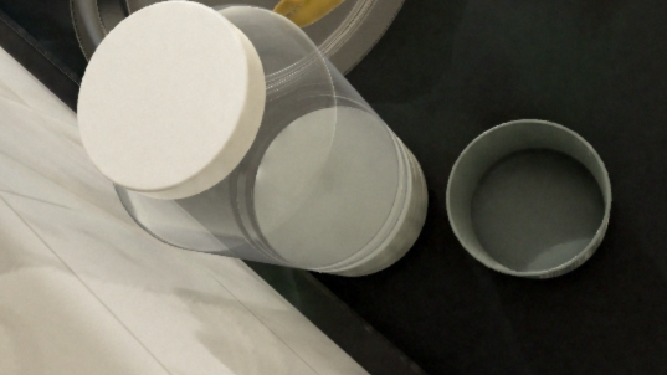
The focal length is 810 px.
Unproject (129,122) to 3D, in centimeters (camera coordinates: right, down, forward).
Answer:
(-9.2, -2.9, 35.9)

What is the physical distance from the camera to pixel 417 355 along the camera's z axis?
57.9 centimetres

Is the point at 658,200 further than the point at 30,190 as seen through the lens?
Yes

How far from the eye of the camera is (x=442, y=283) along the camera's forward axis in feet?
1.912

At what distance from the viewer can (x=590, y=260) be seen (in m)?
0.552

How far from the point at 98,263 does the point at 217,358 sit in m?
0.074

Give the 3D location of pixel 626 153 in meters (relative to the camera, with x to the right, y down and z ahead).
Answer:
(0.197, -0.023, 0.557)

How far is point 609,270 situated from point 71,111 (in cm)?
44.7

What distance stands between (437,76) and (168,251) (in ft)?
0.819

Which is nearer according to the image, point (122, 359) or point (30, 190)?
point (122, 359)

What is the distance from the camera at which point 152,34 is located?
0.364m

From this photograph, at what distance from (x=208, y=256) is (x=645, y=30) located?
33.8 cm

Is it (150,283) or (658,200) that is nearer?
(150,283)

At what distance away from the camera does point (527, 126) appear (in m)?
0.529

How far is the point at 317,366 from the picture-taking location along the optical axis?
0.486 meters

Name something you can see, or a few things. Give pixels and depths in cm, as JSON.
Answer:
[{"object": "clear plastic container", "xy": [353, 180], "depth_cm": 42.4}]

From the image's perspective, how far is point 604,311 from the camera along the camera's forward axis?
1.781 feet

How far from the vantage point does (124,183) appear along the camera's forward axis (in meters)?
0.354
